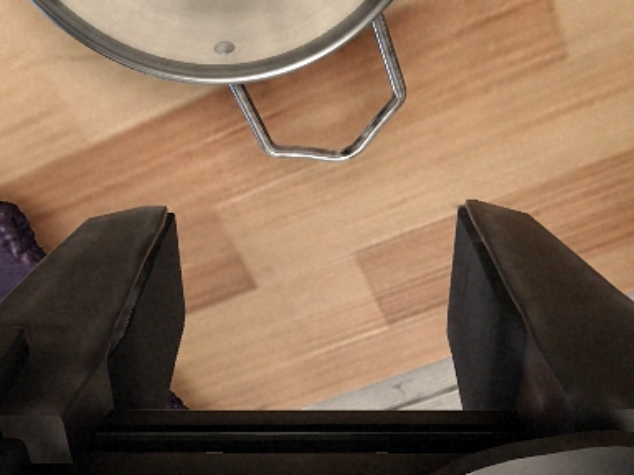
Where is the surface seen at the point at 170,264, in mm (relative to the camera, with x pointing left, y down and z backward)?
(22, 4, -102)

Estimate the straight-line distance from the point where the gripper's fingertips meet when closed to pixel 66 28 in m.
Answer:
0.079

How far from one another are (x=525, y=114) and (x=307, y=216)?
0.067 m

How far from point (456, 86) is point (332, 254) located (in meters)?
0.061

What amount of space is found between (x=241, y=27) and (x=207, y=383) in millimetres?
122

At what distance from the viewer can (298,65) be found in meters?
0.149

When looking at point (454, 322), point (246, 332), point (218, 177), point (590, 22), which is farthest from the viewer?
point (246, 332)

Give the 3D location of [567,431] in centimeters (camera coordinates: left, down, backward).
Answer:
(-2.2, 1.7, -6.1)

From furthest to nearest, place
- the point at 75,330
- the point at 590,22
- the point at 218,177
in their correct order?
the point at 218,177
the point at 590,22
the point at 75,330

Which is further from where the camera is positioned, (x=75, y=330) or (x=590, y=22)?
(x=590, y=22)

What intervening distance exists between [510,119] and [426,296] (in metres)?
0.060

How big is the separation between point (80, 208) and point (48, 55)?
0.145 feet

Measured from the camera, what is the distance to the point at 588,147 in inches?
7.51

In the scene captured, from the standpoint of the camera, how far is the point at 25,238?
0.657 ft

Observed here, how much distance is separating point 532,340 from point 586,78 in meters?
0.134

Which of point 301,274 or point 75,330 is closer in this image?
point 75,330

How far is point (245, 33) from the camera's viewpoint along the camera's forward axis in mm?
159

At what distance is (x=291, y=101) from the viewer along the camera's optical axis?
0.185 m

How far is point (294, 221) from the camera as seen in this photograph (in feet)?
0.663

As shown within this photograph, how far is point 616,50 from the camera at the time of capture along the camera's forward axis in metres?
0.178

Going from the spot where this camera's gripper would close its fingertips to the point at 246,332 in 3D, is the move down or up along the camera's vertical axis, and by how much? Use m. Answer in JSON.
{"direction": "down", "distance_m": 0.027}

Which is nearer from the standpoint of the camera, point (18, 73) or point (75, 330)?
point (75, 330)

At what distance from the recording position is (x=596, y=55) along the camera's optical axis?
0.586 feet

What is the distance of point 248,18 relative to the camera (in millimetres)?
162

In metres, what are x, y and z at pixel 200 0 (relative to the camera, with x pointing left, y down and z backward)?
(0.028, -0.056, -0.163)

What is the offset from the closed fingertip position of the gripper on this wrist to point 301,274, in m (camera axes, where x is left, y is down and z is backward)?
(0.003, 0.008, -0.102)

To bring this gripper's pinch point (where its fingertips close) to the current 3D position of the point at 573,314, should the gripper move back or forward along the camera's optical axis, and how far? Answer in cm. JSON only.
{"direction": "back", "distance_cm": 3.7}
